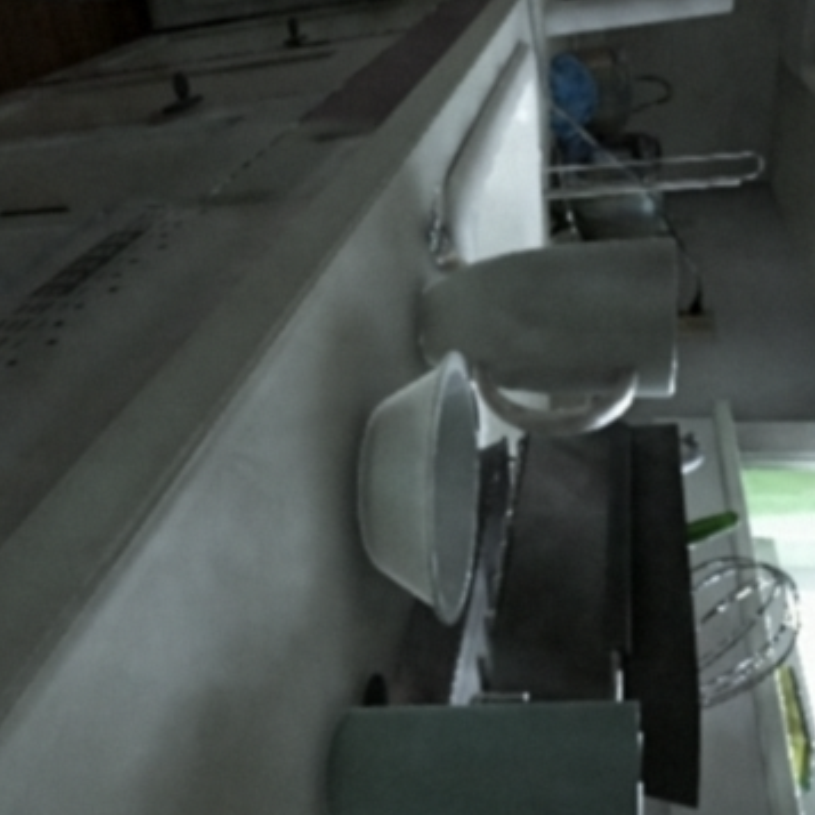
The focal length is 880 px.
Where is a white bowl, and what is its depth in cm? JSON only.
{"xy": [400, 471], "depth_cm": 40.8}
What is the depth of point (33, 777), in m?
0.197
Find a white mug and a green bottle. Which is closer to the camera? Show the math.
White mug: at (498, 332), depth ~ 52.9 cm
Green bottle: at (809, 501), depth ~ 118.7 cm
Compare the depths: 52.9 < 118.7
Answer: white mug
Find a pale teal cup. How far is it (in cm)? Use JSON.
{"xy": [471, 781], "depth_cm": 35.9}
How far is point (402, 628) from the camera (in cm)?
53.2
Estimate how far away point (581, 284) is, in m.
0.511
